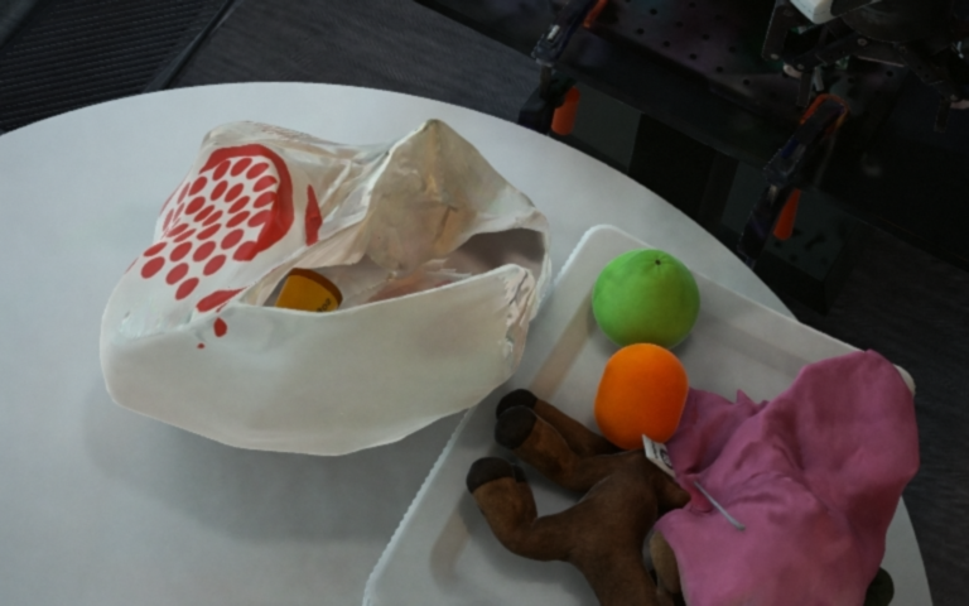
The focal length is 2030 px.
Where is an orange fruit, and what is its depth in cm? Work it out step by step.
Location: (645, 380)
Edge pixels: (624, 448), (658, 346)
Size in pixels = sqrt((658 - 624)**2 + (448 - 346)**2) = 108 px
True size ~ 7.4 cm
Depth = focal length * true size / size in pixels = 2030 * 7.4 / 108 = 139.1 cm
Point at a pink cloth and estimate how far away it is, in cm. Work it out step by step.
Location: (777, 484)
Edge pixels: (676, 477), (912, 477)
Size in pixels = 912 - 676 = 236 px
True size ~ 16.1 cm
Depth = focal length * true size / size in pixels = 2030 * 16.1 / 236 = 138.5 cm
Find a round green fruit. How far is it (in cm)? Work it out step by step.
Location: (665, 304)
Edge pixels: (591, 297), (700, 300)
Size in pixels = sqrt((700 - 591)**2 + (300 - 297)**2) = 109 px
True size ~ 7.8 cm
Depth = focal length * true size / size in pixels = 2030 * 7.8 / 109 = 145.3 cm
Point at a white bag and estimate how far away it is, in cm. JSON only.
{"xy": [427, 349], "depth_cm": 132.7}
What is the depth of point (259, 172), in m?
1.484
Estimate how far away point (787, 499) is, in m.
1.332
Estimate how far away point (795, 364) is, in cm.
147.9
